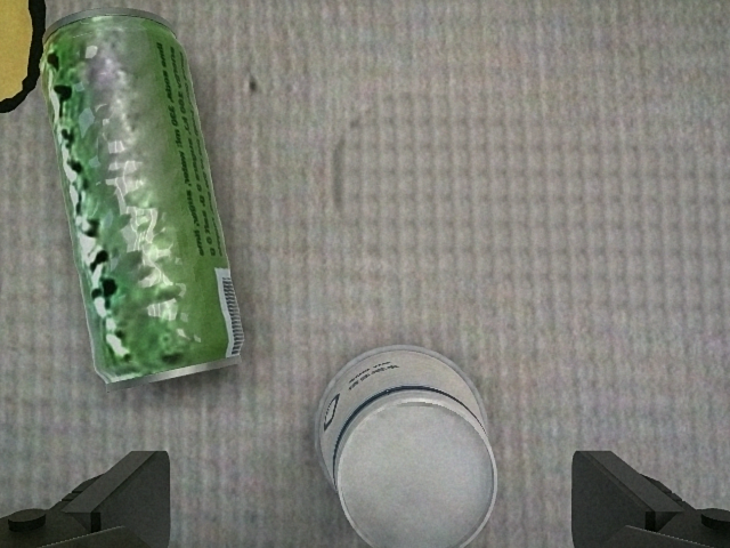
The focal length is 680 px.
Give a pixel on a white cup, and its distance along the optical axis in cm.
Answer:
(378,452), 21.5 cm

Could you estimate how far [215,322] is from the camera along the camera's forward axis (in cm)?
25.1

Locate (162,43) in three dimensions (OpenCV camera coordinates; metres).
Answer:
(-0.078, -0.089, 0.261)

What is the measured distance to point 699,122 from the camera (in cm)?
30.0

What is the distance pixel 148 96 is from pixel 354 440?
0.479 feet

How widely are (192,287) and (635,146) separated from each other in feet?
0.655

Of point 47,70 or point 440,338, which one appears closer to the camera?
point 47,70

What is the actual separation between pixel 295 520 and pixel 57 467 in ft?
0.346

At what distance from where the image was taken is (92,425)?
29.3cm

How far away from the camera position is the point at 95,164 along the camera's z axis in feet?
0.804

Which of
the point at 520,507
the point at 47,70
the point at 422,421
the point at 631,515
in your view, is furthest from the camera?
the point at 520,507

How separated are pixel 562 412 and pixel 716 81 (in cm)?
16.2

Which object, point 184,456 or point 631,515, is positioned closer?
point 631,515

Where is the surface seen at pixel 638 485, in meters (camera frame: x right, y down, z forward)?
(0.048, 0.037, 0.118)

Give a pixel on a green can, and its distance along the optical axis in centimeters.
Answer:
(122, 207), 24.3 centimeters

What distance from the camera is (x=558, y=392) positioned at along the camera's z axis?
0.956ft

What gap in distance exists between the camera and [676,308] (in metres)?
0.294

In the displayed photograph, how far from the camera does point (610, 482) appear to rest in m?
0.121

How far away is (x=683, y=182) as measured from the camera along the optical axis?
0.977 feet
